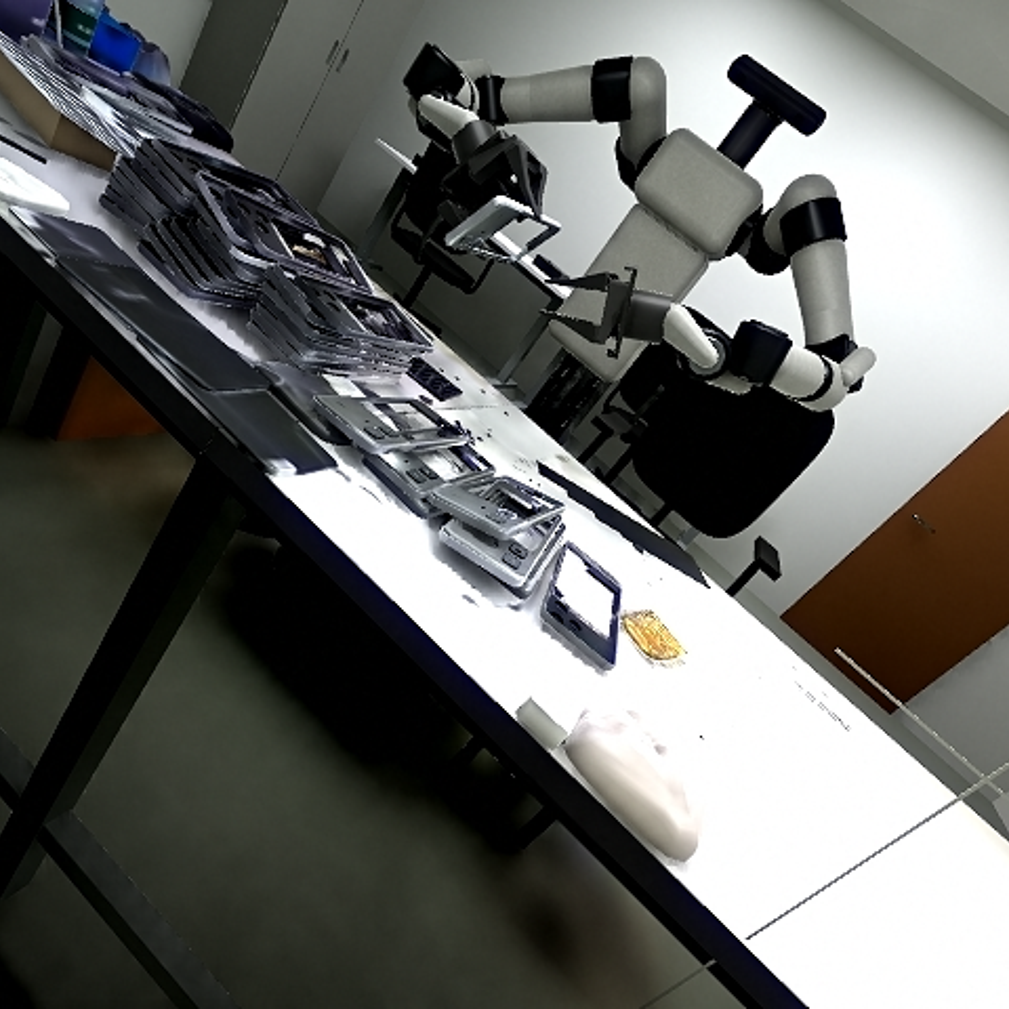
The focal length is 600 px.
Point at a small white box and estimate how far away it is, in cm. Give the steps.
Position in the image: (549, 717)
Opposite edges: (530, 691), (571, 732)
Apparent size = √((571 − 530)² + (732 − 691)²) = 58 px
Physical size ≈ 3.8 cm
Distance from the camera = focal length × physical size / apparent size = 600 × 3.8 / 58 = 39.3 cm
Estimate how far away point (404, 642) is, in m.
0.428
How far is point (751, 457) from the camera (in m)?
1.906
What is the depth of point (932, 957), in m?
0.508
